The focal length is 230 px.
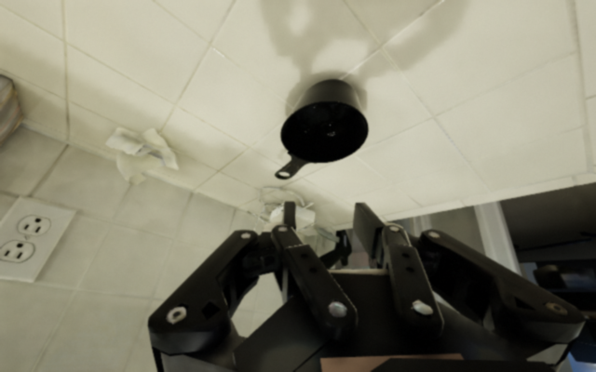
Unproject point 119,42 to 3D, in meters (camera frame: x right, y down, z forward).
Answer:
(-0.176, -0.142, 0.232)

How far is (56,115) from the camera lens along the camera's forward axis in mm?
348

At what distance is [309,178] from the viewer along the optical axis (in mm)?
416

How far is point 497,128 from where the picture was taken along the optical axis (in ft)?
0.880

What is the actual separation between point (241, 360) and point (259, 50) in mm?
237

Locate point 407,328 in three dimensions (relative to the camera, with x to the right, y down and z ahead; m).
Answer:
(0.031, 0.041, 0.067)

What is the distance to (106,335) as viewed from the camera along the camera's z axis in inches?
14.71

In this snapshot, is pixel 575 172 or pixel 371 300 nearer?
pixel 371 300

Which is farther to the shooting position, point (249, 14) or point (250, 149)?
point (250, 149)

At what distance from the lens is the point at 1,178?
347 mm

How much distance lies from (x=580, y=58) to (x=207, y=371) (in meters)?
0.331

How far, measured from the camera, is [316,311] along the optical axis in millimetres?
69

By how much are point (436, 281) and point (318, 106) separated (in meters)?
0.205

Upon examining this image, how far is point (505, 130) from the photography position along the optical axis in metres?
0.269

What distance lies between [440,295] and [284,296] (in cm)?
7.7

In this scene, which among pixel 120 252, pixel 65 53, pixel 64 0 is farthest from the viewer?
pixel 120 252

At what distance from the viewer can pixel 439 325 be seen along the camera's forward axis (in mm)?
64

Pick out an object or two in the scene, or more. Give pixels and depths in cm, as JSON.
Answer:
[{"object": "black container", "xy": [310, 123], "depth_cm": 28.3}, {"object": "crumpled sheet", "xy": [153, 148], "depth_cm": 38.3}, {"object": "white adapter box", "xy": [274, 215], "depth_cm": 52.2}]
